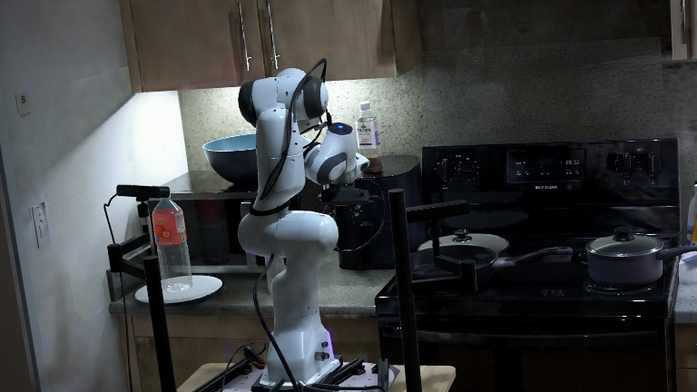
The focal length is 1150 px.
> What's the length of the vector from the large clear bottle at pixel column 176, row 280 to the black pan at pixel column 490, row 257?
3.1 ft
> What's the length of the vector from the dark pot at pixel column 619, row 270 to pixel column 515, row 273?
1.1 ft
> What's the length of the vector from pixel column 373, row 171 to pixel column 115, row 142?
2.6 ft
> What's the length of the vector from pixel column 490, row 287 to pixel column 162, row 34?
4.2 ft
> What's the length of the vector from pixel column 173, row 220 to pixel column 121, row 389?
1.9 ft
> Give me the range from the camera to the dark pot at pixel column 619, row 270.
9.5 ft
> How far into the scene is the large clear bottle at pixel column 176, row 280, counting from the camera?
11.1 ft
